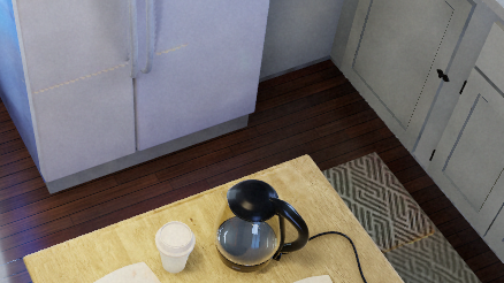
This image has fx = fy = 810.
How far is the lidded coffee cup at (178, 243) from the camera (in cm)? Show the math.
Physical size ≈ 8.6 cm
Edges: (162, 227), (188, 254)
Apparent size = √((188 - 162)² + (254 - 227)²) = 37 px
Depth = focal length × physical size / apparent size = 810 × 8.6 / 37 = 188.3 cm
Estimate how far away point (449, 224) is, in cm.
310.5
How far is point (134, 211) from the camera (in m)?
3.15
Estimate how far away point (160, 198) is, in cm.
318.5
